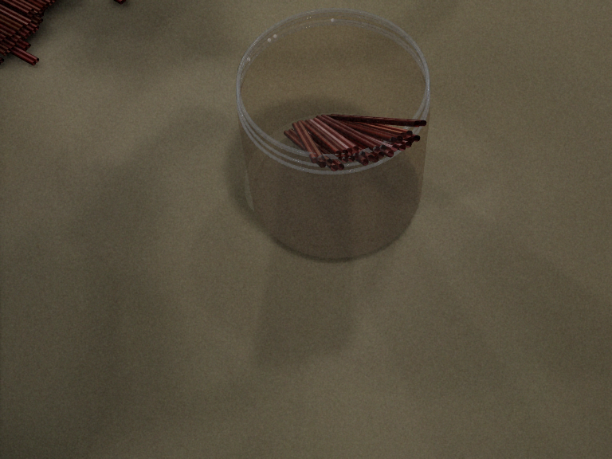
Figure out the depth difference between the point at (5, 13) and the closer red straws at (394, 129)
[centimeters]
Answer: 15.6
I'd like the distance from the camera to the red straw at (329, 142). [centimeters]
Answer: 42.3
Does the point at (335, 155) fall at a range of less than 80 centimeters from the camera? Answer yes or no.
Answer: Yes
